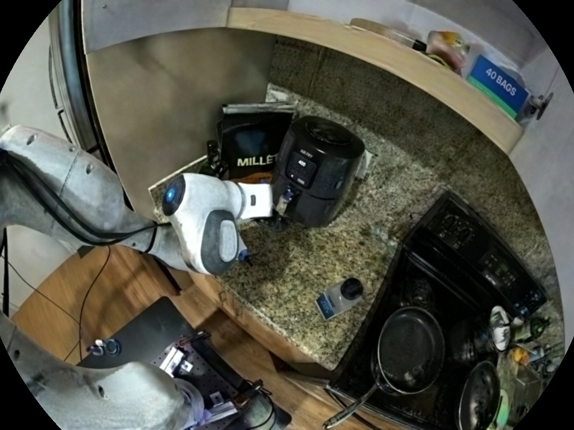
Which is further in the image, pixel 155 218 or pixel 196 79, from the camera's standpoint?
pixel 155 218

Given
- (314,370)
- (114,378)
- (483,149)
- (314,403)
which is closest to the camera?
(114,378)

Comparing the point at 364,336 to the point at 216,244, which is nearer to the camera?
the point at 216,244

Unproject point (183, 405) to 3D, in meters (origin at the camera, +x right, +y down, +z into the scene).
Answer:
(-0.216, 0.398, 0.284)

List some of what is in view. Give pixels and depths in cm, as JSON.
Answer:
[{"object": "fridge door", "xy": [74, 104], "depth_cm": 27.6}, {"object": "air fryer door", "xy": [298, 204], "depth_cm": 70.4}, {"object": "black air fryer", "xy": [324, 172], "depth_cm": 59.1}, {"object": "black frying pan", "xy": [468, 375], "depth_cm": 39.1}]

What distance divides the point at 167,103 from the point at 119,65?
0.201 meters

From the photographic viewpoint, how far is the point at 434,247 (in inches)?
26.57

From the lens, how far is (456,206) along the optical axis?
0.545m

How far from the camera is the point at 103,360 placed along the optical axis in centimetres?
40.9

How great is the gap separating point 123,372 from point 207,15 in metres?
0.743

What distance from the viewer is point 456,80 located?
0.805ft

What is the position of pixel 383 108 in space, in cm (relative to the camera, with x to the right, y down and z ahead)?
(31.7, -35.0, 59.6)

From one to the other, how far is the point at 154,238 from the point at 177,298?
4.173ft

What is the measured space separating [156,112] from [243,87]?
0.357 meters

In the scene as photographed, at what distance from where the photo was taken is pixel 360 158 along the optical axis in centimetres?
61.3

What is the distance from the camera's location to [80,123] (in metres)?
0.320

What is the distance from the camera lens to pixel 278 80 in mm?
762

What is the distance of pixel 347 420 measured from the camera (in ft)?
3.180
